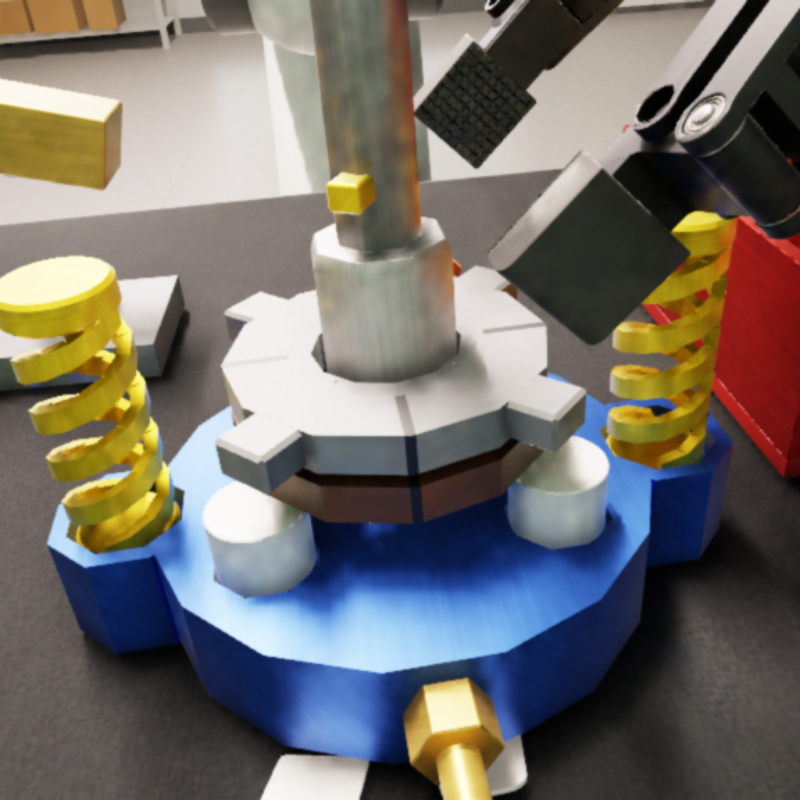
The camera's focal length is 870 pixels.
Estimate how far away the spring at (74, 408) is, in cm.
14.6
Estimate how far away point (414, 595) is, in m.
0.148
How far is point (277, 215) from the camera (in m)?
0.371
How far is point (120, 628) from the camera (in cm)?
16.7
